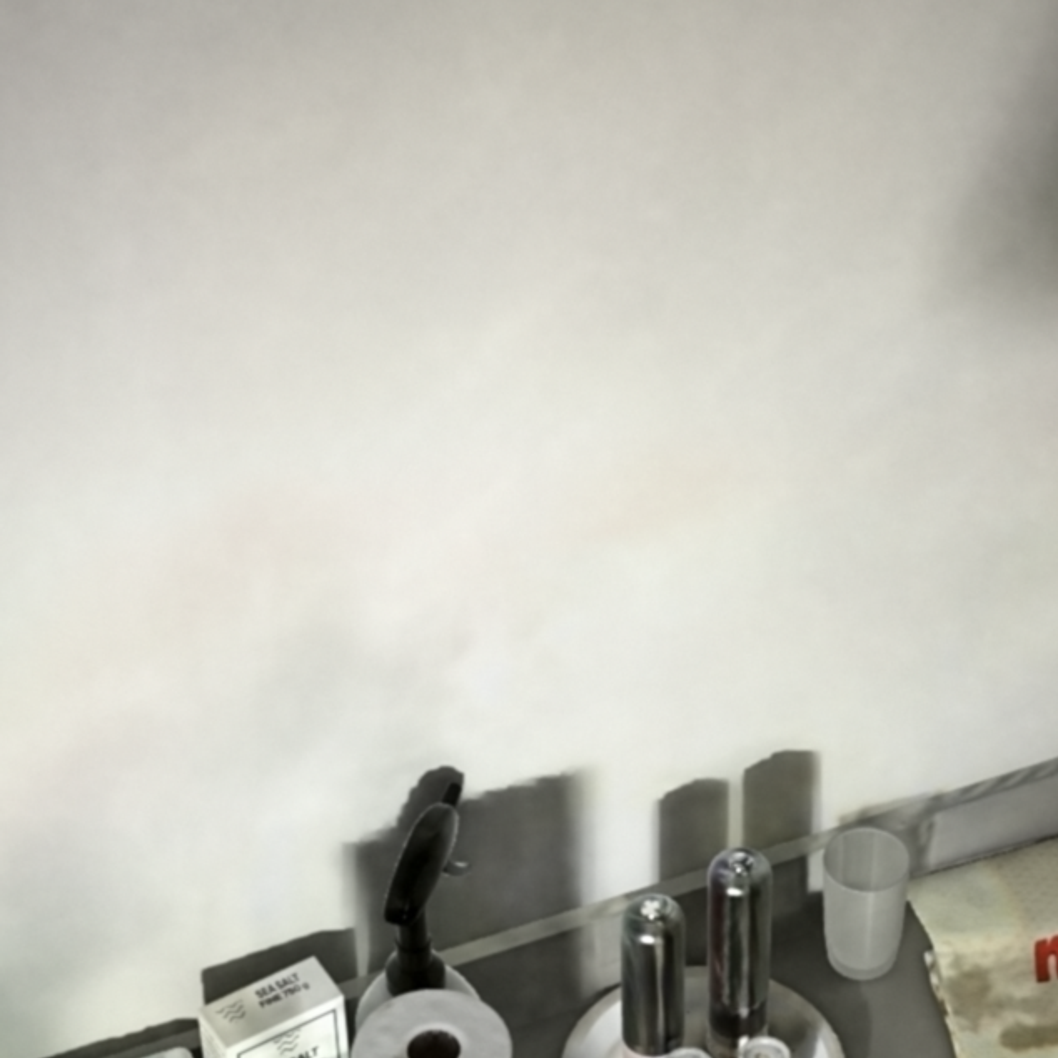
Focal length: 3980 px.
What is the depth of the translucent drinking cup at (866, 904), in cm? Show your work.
Real span ≈ 13.0 cm
Edges: (866, 827), (866, 979)
Span in pixels = 979 - 827 = 152 px
Depth = focal length * real span / span in pixels = 3980 * 13.0 / 152 = 340.4 cm
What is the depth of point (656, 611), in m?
3.011
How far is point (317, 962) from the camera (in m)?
3.057
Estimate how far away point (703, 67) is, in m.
2.677
